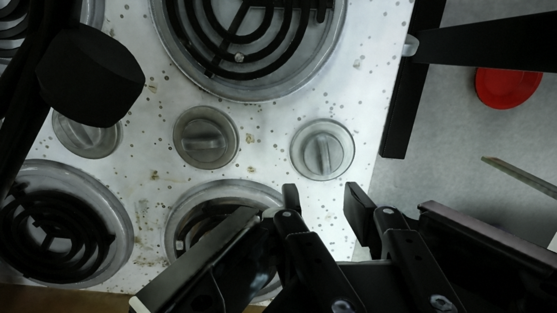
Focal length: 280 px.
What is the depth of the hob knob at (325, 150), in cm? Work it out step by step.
Actual size: about 3.3 cm
Endpoints: (307, 169), (337, 139)
Apparent size = sqrt((337 - 307)^2 + (169 - 139)^2) = 42 px
Distance = focal length * actual size / apparent size = 280 * 3.3 / 42 = 22.0 cm
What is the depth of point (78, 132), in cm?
20.7
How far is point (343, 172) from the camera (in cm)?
23.0
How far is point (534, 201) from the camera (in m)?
0.885
